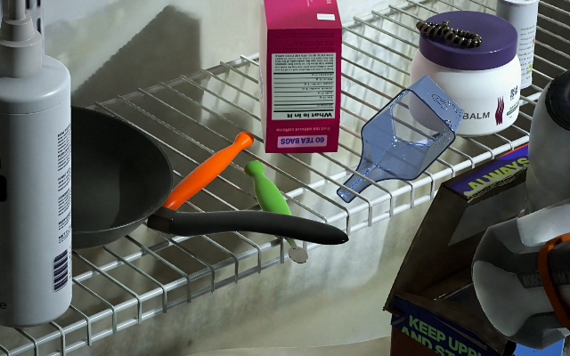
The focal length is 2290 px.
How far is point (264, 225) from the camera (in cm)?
186.6
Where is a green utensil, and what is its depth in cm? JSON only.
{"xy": [262, 184], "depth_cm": 198.6}
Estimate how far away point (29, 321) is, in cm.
179.5
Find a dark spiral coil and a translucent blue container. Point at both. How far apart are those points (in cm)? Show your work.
Dark spiral coil: pixel (471, 37), depth ~ 207.7 cm
Translucent blue container: pixel (397, 157), depth ~ 206.4 cm
Difference across the image ~ 12.8 cm
Depth difference = 207.7 - 206.4 = 1.3 cm
Straight-line distance = sqrt(difference across the image**2 + depth difference**2) = sqrt(12.8**2 + 1.3**2) = 12.9 cm
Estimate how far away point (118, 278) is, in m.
2.299
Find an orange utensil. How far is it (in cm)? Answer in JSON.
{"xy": [197, 180], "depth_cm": 199.1}
